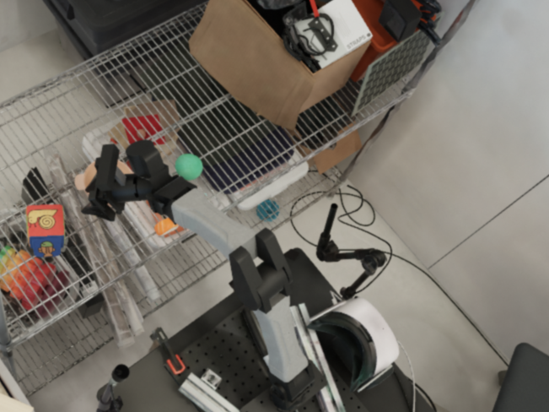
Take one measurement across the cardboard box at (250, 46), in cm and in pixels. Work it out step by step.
Real size ~ 41.3 cm
Edge pixels: (199, 21), (338, 89)
Size in pixels = sqrt((338 - 199)**2 + (89 - 21)**2) = 155 px
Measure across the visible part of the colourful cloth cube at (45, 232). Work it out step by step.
Real size ~ 12.1 cm
Edge pixels: (45, 204), (45, 257)
Size in pixels = 257 - 204 = 53 px
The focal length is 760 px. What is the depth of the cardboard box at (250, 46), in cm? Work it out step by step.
Depth = focal length * real size / size in pixels = 760 * 41.3 / 155 = 202.5 cm
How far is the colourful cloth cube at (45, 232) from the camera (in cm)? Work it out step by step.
Depth = focal length * real size / size in pixels = 760 * 12.1 / 53 = 173.5 cm
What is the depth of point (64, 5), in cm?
226.6
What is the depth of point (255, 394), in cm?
166.7
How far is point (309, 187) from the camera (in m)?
2.81
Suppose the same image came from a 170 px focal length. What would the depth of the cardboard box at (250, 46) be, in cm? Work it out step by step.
Depth = focal length * real size / size in pixels = 170 * 41.3 / 155 = 45.3 cm
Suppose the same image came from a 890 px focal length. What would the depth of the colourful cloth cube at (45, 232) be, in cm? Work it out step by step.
Depth = focal length * real size / size in pixels = 890 * 12.1 / 53 = 203.2 cm
